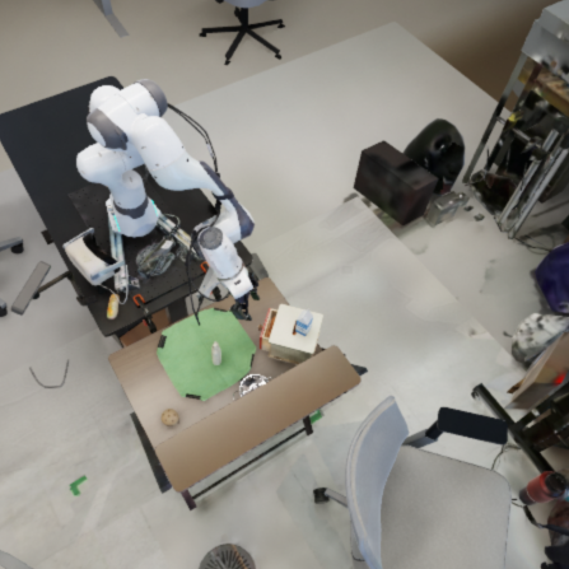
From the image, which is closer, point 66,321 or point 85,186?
point 85,186

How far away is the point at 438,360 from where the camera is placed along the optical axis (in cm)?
260.7

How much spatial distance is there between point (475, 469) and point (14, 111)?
2.354 m

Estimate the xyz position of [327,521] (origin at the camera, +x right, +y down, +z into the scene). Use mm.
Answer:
(178, 973, 2180)

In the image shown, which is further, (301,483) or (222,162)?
(222,162)

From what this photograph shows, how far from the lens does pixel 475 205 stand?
124.88 inches

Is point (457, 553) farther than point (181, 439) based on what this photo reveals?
Yes

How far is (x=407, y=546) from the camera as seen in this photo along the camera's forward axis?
1715mm

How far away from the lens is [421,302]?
278.6 cm

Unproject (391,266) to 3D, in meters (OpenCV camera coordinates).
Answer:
(0.576, -0.095, 2.901)

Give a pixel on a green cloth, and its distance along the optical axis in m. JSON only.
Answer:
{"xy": [181, 365], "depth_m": 1.759}

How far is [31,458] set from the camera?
2255 millimetres

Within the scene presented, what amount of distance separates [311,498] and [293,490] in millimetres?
80

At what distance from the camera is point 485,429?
67.60 inches

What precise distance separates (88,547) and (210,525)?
18.98 inches

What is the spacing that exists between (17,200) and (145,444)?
1.866m

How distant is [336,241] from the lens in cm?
297.7

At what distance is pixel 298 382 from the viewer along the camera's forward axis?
1616mm

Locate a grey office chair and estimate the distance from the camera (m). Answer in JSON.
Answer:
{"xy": [432, 528], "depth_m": 1.748}
